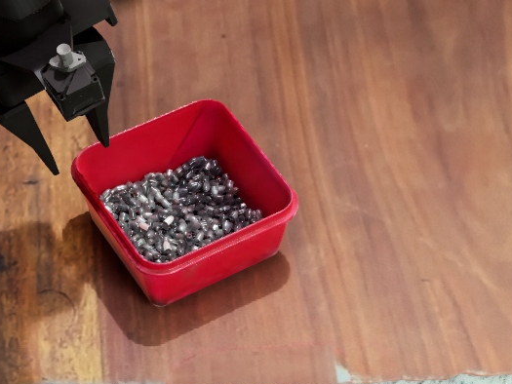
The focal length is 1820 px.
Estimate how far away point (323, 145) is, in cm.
127.8
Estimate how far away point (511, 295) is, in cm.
120.3
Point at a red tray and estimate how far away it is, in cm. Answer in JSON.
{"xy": [279, 200], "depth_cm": 119.2}
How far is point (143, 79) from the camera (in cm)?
130.9
